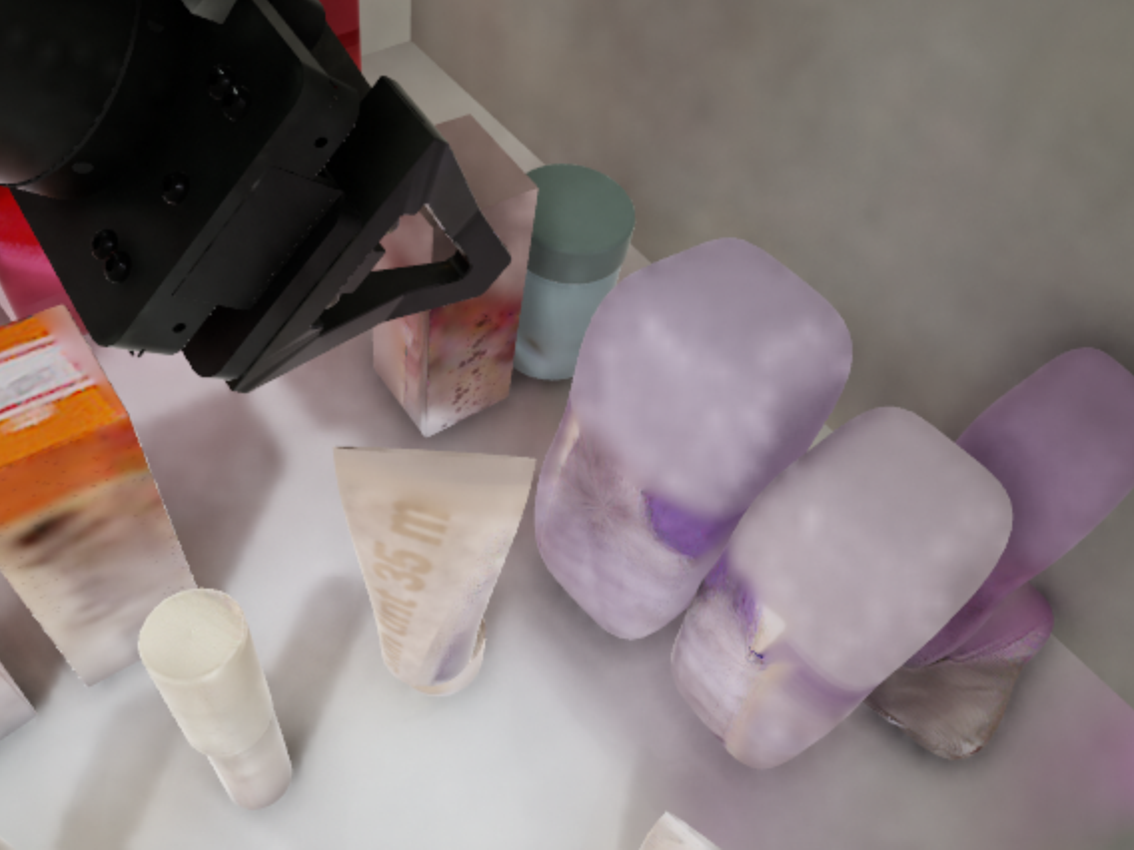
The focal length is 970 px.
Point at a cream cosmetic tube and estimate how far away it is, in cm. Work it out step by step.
Pixel: (256, 789)
Opposite edges: (225, 791), (285, 748)
Size in pixels = sqrt((285 - 225)**2 + (791 - 748)**2) = 74 px
Actual size ~ 1.9 cm
Distance from the camera = focal length * actual size / size in pixels = 970 * 1.9 / 74 = 24.9 cm
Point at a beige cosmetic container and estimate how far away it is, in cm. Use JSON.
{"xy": [436, 533], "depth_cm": 21.4}
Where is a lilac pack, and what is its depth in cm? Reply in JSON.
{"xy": [659, 356], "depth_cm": 21.3}
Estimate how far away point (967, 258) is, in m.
0.29
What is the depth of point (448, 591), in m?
0.23
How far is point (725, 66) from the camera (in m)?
0.33
